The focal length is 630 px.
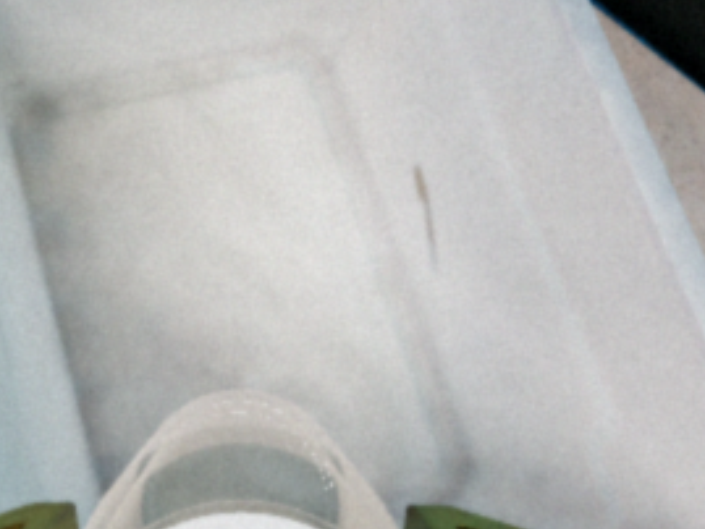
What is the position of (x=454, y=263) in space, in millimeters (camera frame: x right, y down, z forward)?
(45, -3, 325)

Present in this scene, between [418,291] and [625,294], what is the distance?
13.6 centimetres

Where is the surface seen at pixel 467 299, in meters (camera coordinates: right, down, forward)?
(0.050, 0.015, 0.324)

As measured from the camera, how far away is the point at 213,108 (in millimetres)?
356

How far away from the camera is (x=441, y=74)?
291mm

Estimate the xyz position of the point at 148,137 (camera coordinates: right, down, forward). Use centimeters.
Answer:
(-12.0, -7.4, 34.1)

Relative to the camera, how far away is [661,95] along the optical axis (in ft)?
1.53

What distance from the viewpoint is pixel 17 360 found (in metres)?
0.21

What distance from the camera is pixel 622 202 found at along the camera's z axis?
23.1 centimetres

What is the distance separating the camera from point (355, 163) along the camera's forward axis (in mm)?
380

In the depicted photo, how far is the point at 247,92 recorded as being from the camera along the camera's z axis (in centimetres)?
36.5

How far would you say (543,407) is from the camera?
298 mm

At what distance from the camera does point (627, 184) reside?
0.23 m
